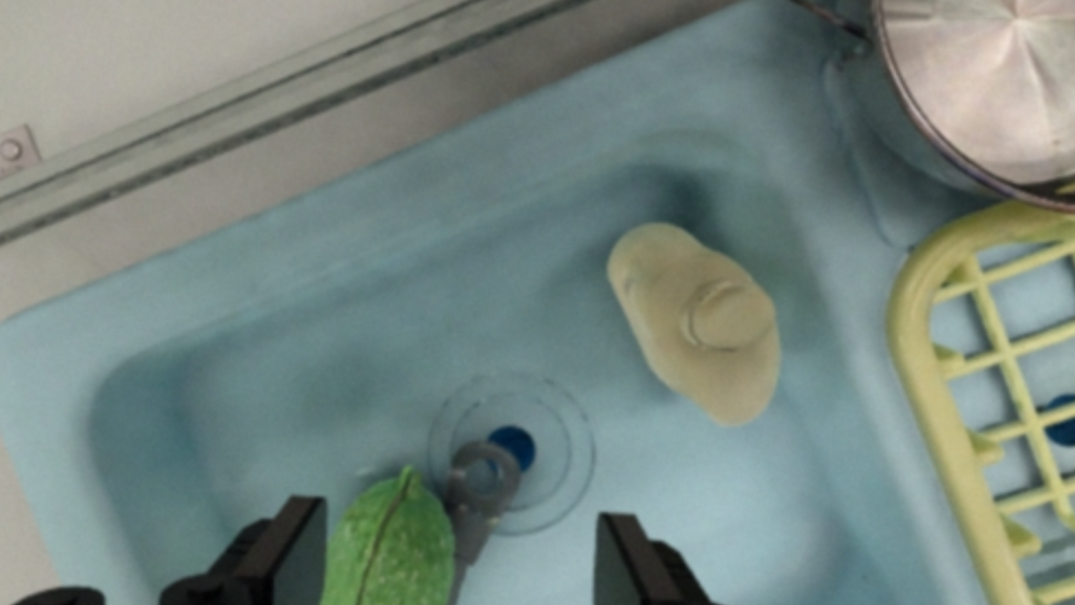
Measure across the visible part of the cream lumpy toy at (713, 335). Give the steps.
Actual size ≈ 6.3 cm
Edge pixels: (618, 240), (772, 395)
Apparent size = √((772 - 618)² + (395 - 240)²) = 218 px
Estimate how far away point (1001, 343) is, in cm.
23.6
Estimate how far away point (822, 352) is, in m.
0.20
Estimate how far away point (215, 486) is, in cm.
25.5
